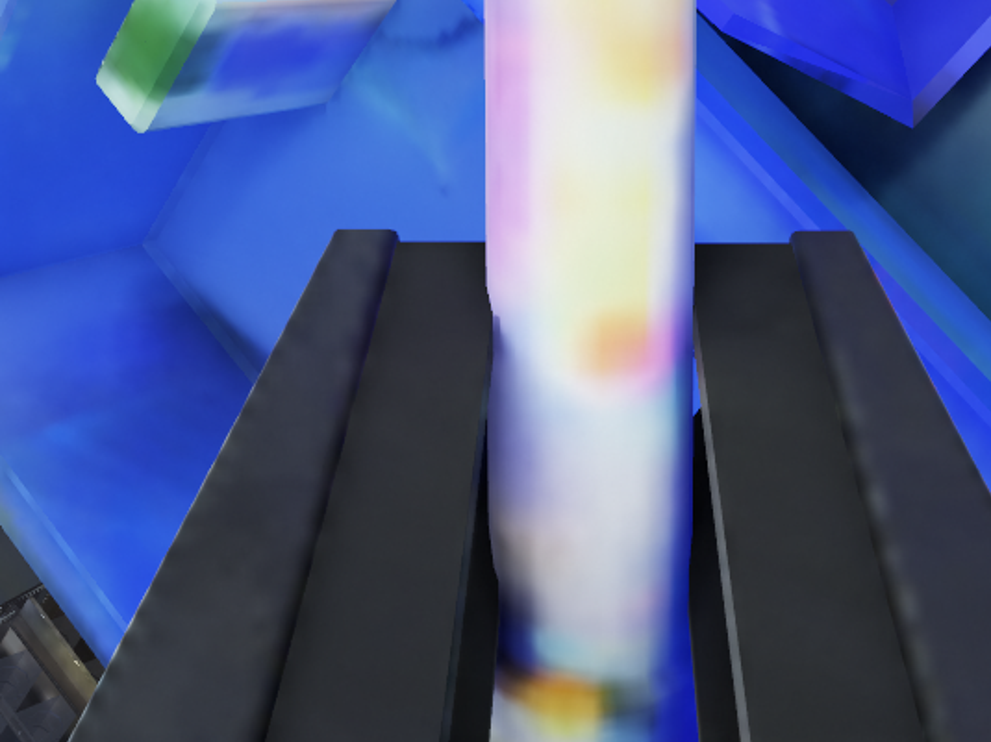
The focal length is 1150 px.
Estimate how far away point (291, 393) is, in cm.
6.8
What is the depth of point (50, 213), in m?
0.270
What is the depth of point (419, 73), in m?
0.254
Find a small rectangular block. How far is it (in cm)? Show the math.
Location: (273, 49)
Endpoints: (114, 37), (370, 37)
Span in the image = 370 - 114 = 256 px
True span: about 5.5 cm
Distance from the camera = focal length * true span / span in the image = 1150 * 5.5 / 256 = 24.7 cm
